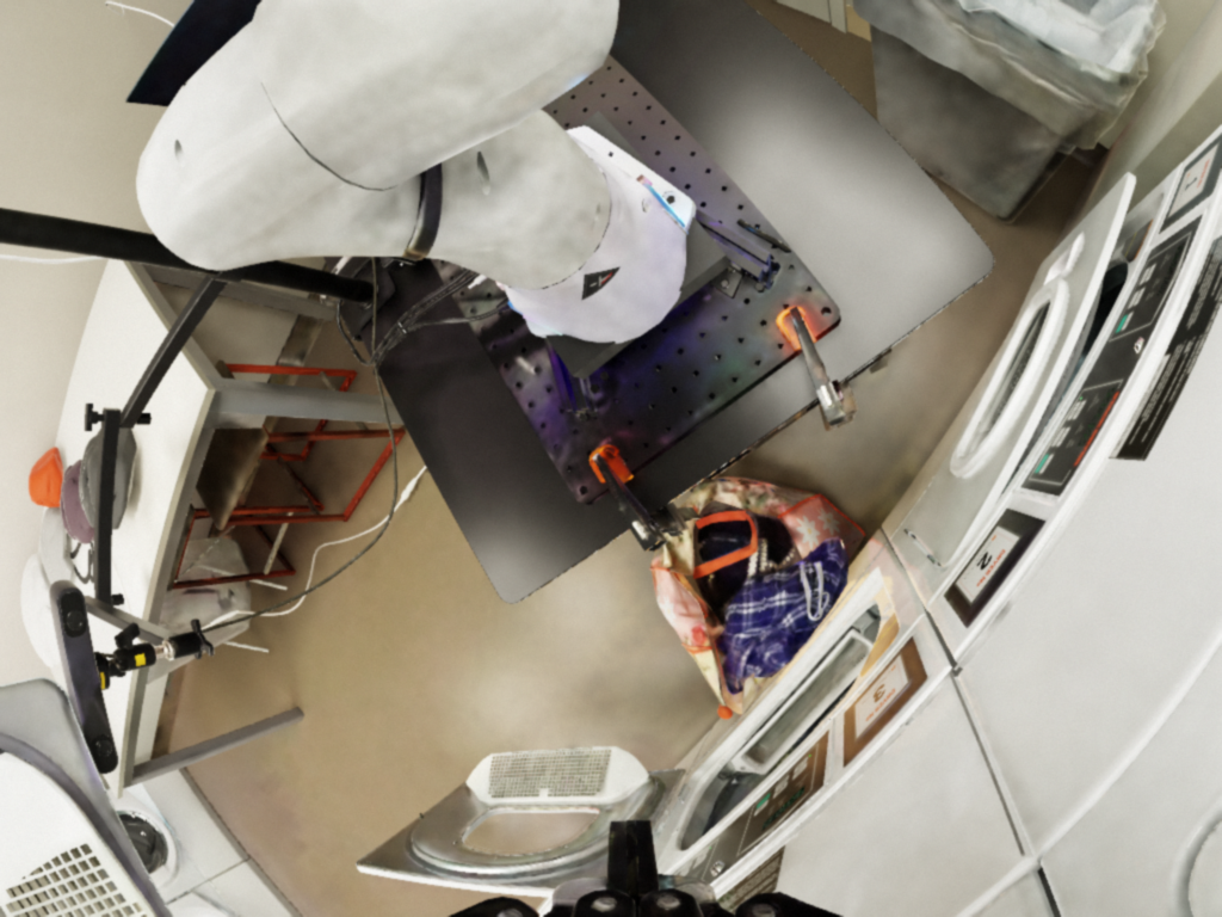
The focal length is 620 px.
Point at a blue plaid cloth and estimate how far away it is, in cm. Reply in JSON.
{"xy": [767, 646], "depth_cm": 125.8}
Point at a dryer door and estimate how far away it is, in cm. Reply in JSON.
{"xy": [1050, 354], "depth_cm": 64.1}
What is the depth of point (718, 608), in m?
1.42
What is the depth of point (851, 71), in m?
1.49
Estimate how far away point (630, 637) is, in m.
1.73
